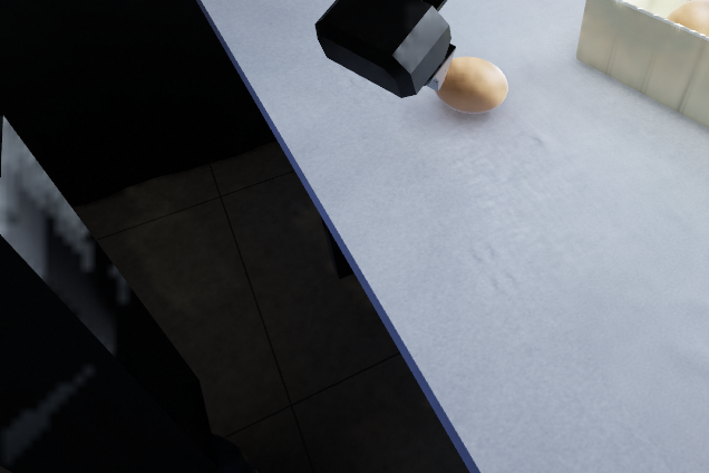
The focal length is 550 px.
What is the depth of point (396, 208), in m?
0.375
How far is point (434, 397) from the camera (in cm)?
29.0
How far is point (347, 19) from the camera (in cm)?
27.0
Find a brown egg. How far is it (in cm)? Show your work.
Pixel: (462, 80)
Edge pixels: (460, 111), (488, 61)
Size in the image = sqrt((488 - 460)**2 + (111 - 61)**2) = 57 px
True size ~ 4.3 cm
Depth = focal length * true size / size in the image = 550 * 4.3 / 57 = 41.5 cm
